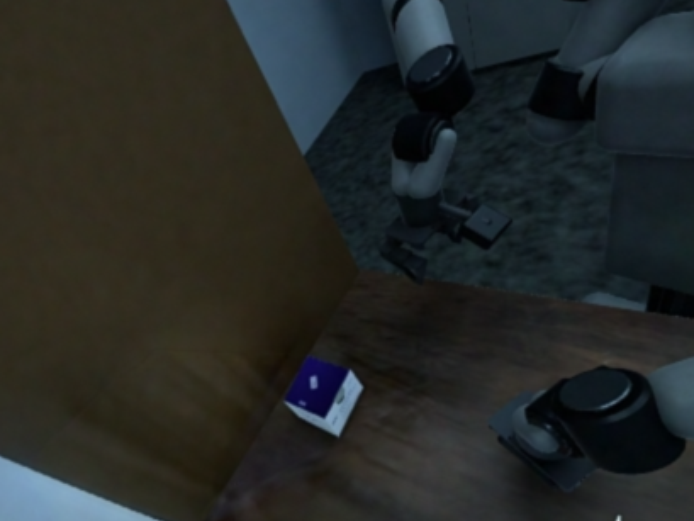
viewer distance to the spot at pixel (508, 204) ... 2020 mm.
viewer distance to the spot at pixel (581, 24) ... 669 mm.
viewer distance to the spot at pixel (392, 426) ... 663 mm.
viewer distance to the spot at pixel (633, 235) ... 780 mm.
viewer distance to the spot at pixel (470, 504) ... 556 mm.
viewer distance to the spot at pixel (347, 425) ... 686 mm.
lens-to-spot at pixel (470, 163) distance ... 2316 mm.
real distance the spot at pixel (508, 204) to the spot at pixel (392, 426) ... 1552 mm.
